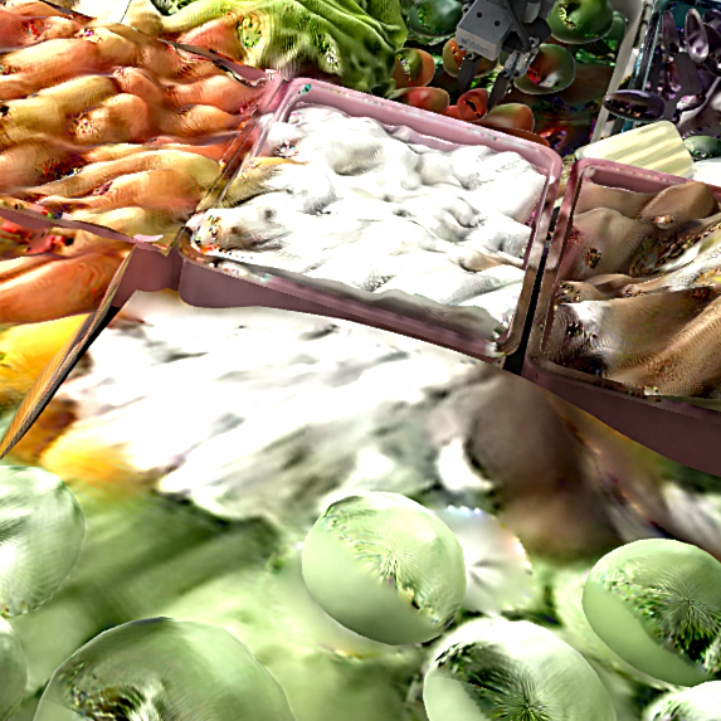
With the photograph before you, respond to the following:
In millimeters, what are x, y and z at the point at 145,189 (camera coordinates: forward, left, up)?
(1052, 191, 152)

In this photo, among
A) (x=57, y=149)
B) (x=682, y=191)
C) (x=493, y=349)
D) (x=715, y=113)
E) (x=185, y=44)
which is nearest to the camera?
(x=493, y=349)

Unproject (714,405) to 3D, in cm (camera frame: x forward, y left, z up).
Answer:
(95.2, -27.1, -3.4)

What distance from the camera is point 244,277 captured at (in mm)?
1002

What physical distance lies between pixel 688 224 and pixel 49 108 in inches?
24.47

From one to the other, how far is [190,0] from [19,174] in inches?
13.13

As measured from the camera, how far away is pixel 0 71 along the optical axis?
3.922 ft

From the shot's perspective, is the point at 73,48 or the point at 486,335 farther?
the point at 73,48

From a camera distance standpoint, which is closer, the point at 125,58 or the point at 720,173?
the point at 125,58

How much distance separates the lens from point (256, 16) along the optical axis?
1.27 metres

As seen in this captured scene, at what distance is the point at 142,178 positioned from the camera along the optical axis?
3.460 ft

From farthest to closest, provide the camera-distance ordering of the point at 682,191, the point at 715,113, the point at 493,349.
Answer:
1. the point at 715,113
2. the point at 682,191
3. the point at 493,349

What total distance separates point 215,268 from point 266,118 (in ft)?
0.83

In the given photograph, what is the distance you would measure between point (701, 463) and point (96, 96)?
2.155ft

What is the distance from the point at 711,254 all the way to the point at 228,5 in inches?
22.73

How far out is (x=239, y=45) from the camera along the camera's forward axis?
127.6cm

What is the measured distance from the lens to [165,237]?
1.01m

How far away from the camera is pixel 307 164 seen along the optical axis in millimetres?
1143

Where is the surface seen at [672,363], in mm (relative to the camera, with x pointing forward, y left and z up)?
(974, -246, -2)

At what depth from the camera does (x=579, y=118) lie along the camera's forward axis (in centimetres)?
142.2

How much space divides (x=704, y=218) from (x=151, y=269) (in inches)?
21.32

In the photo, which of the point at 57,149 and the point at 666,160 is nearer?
the point at 57,149

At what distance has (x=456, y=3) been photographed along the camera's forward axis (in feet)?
4.66
